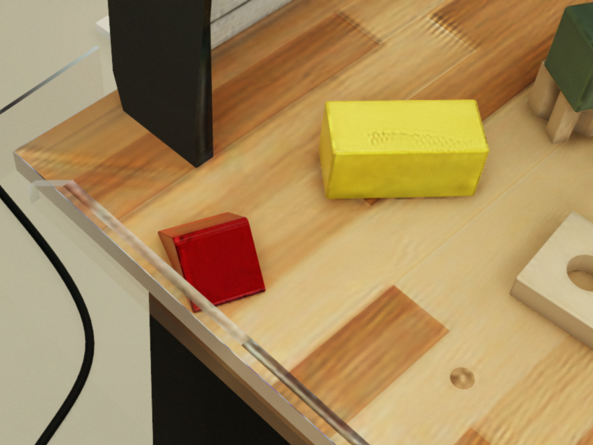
the yellow block at (404, 135) width across (centimetres) = 3.8
the yellow block at (404, 135) measured length (centimetres) = 6.7
direct distance the red triangular block at (221, 271)–the yellow block at (404, 135) (centimetres) = 8.9
